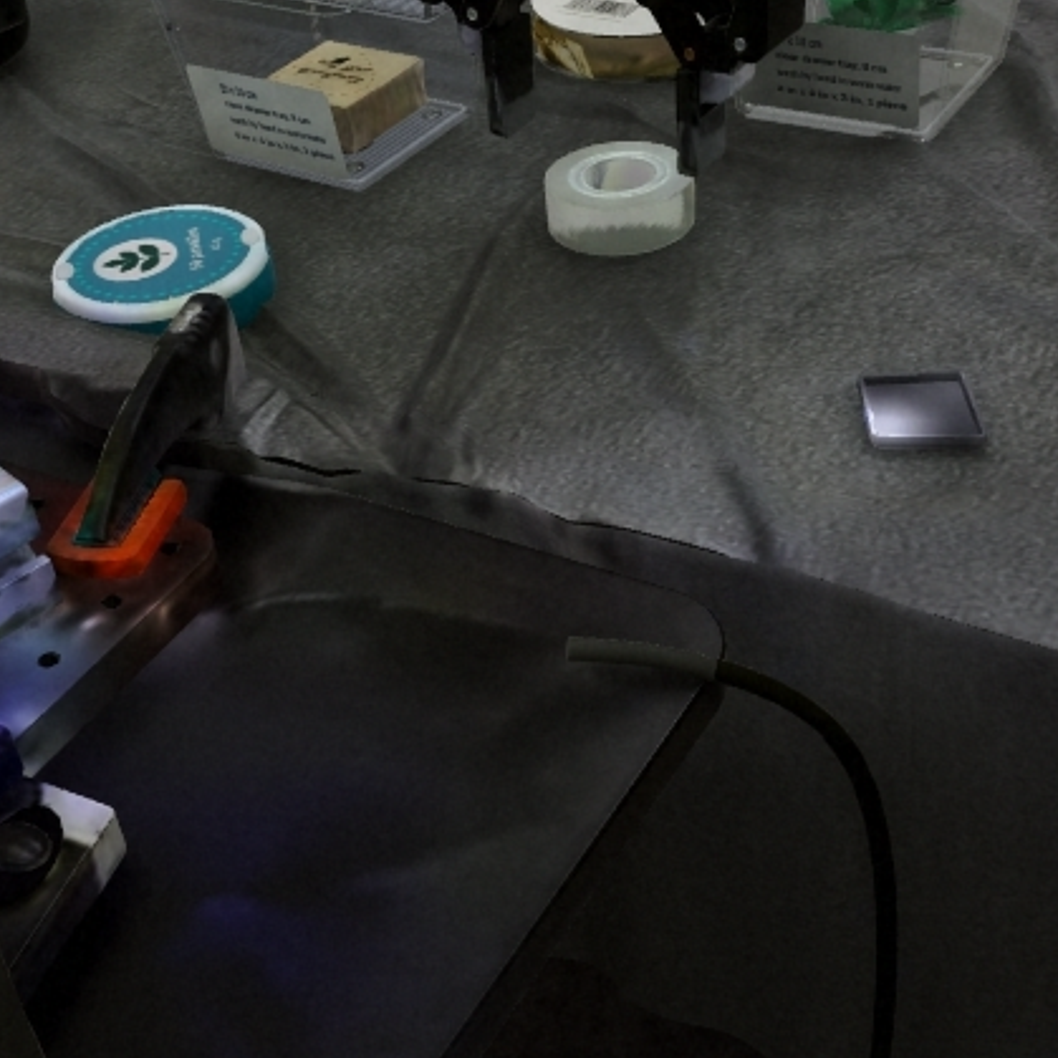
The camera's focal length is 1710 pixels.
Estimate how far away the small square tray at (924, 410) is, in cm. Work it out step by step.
Actual size ≈ 3.3 cm
Edge pixels: (863, 410), (979, 410)
Size in pixels = 979 - 863 = 116 px
Depth = focal length * actual size / size in pixels = 1710 * 3.3 / 116 = 48.6 cm
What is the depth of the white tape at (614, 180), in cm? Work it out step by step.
Actual size ≈ 5.2 cm
Edge pixels: (545, 198), (694, 198)
Size in pixels = 694 - 545 = 149 px
Depth = focal length * actual size / size in pixels = 1710 * 5.2 / 149 = 59.7 cm
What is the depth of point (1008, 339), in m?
0.53
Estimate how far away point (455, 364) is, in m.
0.55
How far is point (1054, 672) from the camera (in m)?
0.43
